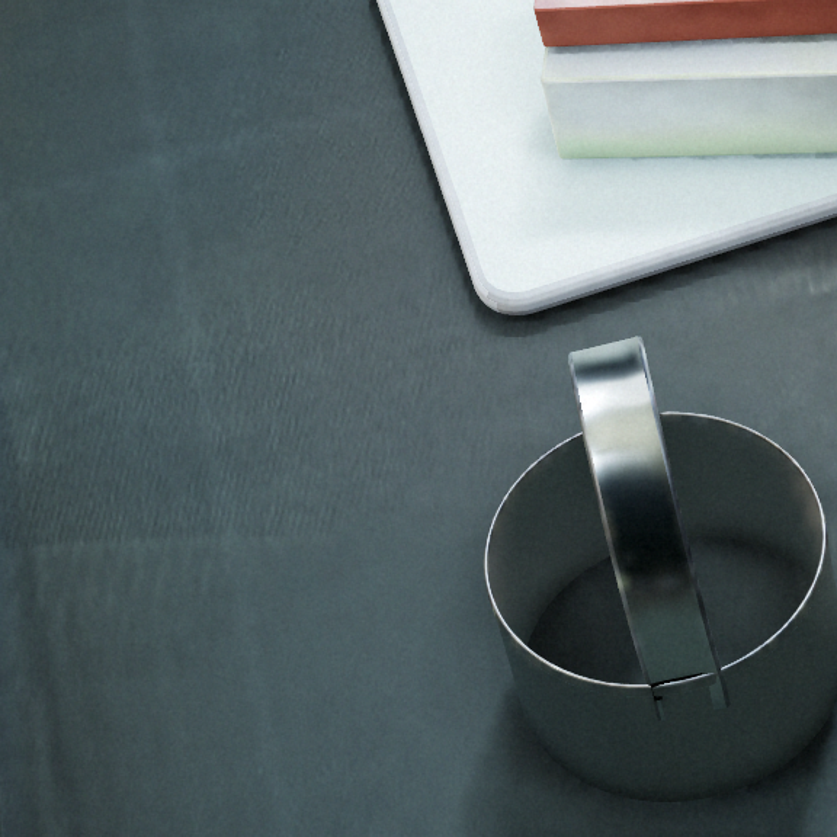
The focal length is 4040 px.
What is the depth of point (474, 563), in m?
0.700
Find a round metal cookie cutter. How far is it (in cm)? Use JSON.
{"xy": [737, 728], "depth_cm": 65.0}
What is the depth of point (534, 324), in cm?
73.1
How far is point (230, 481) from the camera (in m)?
0.720
